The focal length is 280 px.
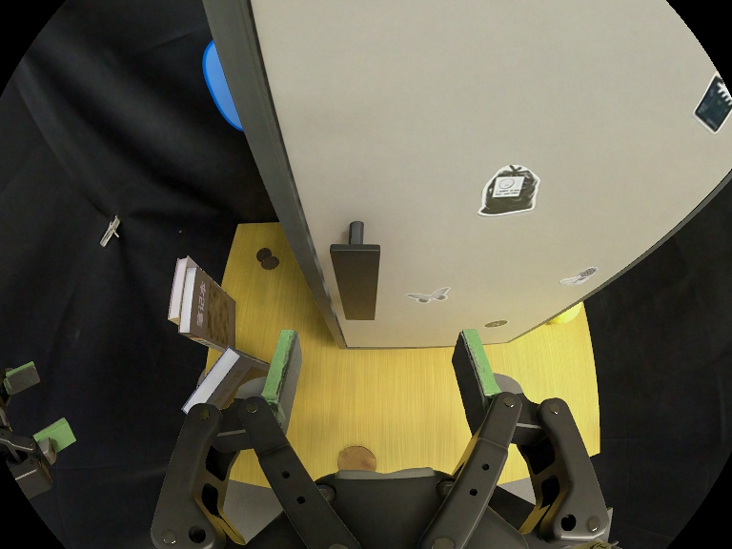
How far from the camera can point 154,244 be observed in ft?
2.869

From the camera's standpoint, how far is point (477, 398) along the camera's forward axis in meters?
0.096

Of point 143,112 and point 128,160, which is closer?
point 143,112

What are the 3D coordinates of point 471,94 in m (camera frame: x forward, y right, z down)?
(0.102, 0.047, -0.081)

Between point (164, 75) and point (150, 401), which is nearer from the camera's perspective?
point (164, 75)

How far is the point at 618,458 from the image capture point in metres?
0.776

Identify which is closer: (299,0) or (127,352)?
(299,0)

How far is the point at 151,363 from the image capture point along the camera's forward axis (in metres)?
0.918

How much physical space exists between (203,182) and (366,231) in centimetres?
75.7

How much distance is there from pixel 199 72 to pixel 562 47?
2.190 feet

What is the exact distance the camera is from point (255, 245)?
2.819ft

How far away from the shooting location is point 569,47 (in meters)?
0.068

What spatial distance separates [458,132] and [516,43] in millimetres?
55

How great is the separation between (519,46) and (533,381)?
0.820 meters

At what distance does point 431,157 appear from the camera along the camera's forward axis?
13.9 cm

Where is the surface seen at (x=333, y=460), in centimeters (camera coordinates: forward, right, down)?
(58.6, -8.1, 46.2)

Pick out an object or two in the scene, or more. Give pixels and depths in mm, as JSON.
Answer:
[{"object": "brown book", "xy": [199, 318], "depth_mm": 541}]

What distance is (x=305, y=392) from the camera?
0.664 metres
